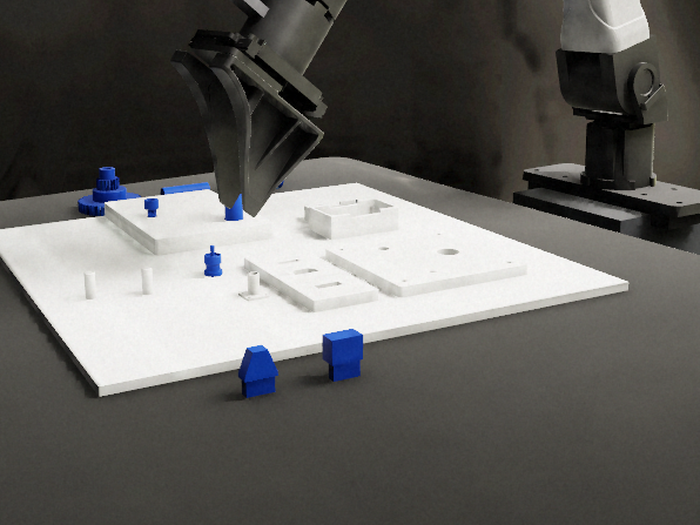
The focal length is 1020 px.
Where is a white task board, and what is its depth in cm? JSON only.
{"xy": [304, 263], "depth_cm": 75.6}
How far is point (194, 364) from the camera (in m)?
0.59
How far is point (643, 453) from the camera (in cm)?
48.6
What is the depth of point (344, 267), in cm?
76.7
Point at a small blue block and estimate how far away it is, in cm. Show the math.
Position in the image: (342, 361)
Edges: (342, 330), (342, 379)
Size in the image = 379 − 330 = 49 px
Actual size ≈ 2.8 cm
Distance = focal length × actual size ÷ size in the image = 1020 × 2.8 ÷ 49 = 58.3 cm
